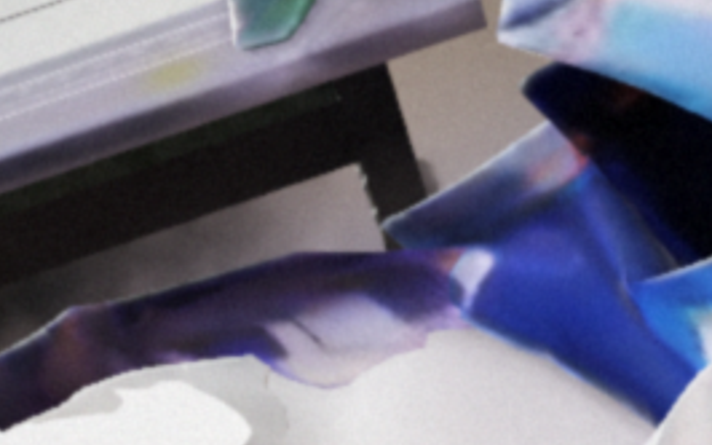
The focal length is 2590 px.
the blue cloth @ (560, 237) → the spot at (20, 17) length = 0.4 m.
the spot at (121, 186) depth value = 2.1 m.
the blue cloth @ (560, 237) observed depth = 1.7 m.
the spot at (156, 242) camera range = 2.6 m.
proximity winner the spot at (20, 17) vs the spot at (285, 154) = The spot at (20, 17).
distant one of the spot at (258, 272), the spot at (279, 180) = The spot at (279, 180).
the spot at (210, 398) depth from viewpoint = 1.6 m.
